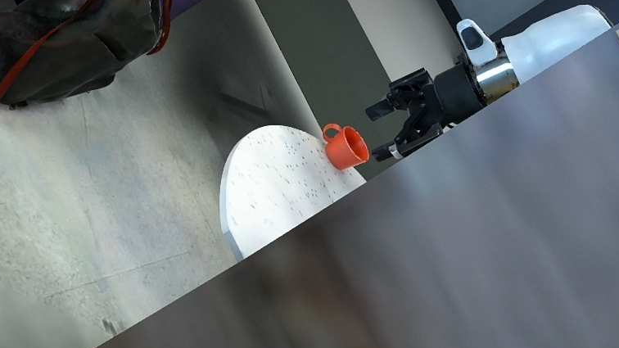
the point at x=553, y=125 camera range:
574 millimeters
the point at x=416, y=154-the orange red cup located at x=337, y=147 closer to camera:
the point at x=416, y=154
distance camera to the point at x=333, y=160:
1004 millimeters
